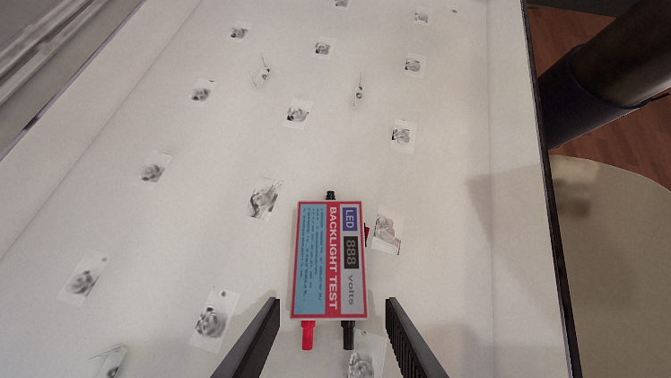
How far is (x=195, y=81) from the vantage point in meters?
0.266

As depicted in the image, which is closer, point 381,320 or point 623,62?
point 381,320

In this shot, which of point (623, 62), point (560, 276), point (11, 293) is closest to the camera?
point (560, 276)

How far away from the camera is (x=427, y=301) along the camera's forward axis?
17.3cm

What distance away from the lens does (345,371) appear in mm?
156

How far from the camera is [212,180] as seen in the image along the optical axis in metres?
0.216

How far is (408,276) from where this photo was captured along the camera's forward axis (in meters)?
0.181

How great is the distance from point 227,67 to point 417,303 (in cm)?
35.2

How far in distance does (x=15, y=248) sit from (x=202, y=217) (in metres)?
0.173

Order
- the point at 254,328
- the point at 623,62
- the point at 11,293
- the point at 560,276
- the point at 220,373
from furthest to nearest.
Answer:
the point at 623,62 → the point at 11,293 → the point at 560,276 → the point at 254,328 → the point at 220,373

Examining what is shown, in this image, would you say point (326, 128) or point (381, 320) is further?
point (326, 128)

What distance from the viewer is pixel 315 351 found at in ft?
0.527

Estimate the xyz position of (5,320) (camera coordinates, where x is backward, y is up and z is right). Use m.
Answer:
(-0.172, -0.110, -0.278)

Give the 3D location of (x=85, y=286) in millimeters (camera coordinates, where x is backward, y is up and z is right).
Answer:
(-179, -86, -220)

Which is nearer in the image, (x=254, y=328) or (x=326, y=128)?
(x=254, y=328)

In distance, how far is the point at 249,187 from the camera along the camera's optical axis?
21.3 centimetres

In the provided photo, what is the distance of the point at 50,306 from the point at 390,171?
1.083 feet

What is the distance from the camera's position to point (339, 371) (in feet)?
0.511

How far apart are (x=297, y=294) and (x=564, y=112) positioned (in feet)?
2.183

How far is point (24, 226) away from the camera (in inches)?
7.88

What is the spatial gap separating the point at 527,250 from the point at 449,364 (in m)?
0.115

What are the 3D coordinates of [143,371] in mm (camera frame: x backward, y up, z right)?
(-157, -141, -149)

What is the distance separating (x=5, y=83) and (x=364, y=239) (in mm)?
486
